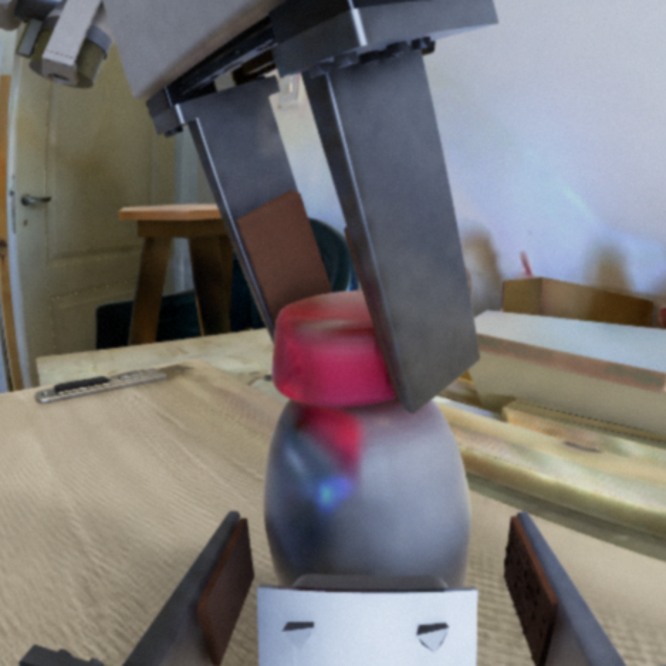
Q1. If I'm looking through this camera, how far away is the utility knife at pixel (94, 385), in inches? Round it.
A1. 16 in

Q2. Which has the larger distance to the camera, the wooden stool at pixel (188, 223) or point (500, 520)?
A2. the wooden stool at pixel (188, 223)

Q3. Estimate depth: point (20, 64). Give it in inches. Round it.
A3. 47 in

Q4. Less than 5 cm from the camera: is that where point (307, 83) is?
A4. no

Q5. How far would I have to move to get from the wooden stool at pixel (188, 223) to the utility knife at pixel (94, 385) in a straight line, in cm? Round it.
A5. 44 cm

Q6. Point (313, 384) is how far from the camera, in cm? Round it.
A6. 13 cm

